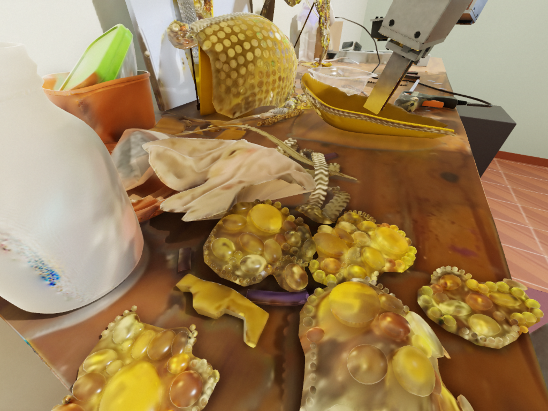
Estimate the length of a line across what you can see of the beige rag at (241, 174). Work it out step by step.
True size ≈ 13.1 cm
Edges: (161, 181), (304, 169)
Size in pixels = √((304 − 161)² + (181 − 169)²) = 144 px
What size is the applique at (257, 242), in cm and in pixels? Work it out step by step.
True size ≈ 7.4 cm
Edges: (211, 231), (312, 256)
Size in pixels = √((312 − 211)² + (256 − 231)²) = 104 px
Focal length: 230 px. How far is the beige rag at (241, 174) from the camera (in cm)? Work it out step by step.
Distance from the camera = focal length × true size / size in pixels = 230 × 13.1 / 144 = 20.9 cm
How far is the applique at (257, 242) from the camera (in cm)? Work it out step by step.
Distance from the camera = focal length × true size / size in pixels = 230 × 7.4 / 104 = 16.4 cm
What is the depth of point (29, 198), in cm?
9.3
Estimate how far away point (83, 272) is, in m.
0.123
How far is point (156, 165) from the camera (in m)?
0.202
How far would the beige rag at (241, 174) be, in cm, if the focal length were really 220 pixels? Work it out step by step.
Distance from the camera = focal length × true size / size in pixels = 220 × 13.1 / 144 = 20.0 cm
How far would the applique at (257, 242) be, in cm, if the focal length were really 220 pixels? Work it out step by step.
Distance from the camera = focal length × true size / size in pixels = 220 × 7.4 / 104 = 15.7 cm
